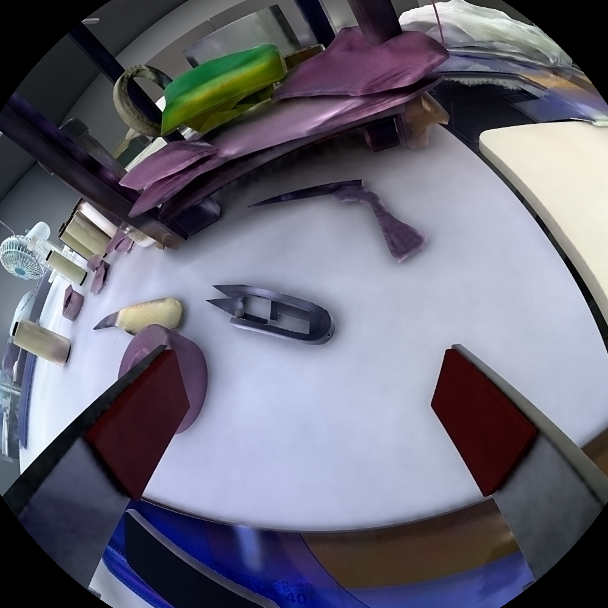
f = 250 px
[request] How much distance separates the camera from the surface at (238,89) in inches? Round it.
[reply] 7 inches
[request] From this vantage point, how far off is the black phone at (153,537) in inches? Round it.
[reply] 4 inches
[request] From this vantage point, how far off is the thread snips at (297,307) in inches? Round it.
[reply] 6 inches
